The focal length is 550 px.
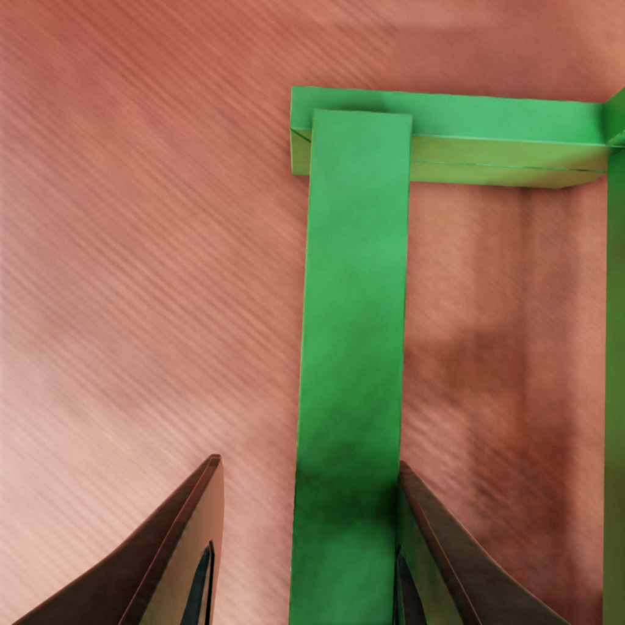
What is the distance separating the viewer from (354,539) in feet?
0.276

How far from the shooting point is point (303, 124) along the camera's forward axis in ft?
0.320

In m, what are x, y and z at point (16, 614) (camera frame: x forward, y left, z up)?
(0.116, 0.063, -0.064)

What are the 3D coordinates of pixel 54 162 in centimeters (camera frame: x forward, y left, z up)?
(12.3, 5.8, 3.3)

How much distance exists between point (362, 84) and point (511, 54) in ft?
0.115

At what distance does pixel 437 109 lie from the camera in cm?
9.8

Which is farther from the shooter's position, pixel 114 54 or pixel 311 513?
pixel 114 54

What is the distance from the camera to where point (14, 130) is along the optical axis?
12.3 centimetres

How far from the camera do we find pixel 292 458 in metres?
0.120

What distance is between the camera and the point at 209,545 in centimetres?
8.2

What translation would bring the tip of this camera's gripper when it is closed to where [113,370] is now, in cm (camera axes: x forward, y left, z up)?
(2.4, 4.2, 1.8)

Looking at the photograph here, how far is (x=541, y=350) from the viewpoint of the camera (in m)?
0.123

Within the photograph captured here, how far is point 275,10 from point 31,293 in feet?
0.277

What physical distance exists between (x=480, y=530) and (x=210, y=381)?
6.7 cm

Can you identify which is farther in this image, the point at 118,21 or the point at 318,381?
the point at 118,21

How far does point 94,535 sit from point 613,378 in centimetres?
10.8

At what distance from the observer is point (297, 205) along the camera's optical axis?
12.4 cm

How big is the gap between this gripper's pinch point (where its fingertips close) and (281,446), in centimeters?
2.5

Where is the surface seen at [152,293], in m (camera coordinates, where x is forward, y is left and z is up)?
(0.122, 0.035, 0.004)

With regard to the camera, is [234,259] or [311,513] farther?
[234,259]

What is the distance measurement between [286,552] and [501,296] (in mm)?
73

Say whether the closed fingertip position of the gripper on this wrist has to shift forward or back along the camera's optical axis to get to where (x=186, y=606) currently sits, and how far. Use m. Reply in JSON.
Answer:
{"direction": "back", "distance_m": 0.019}

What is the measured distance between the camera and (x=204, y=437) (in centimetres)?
12.0

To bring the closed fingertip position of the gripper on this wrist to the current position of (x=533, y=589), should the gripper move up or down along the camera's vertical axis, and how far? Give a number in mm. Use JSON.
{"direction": "down", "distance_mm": 29}

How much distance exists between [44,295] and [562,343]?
0.115m
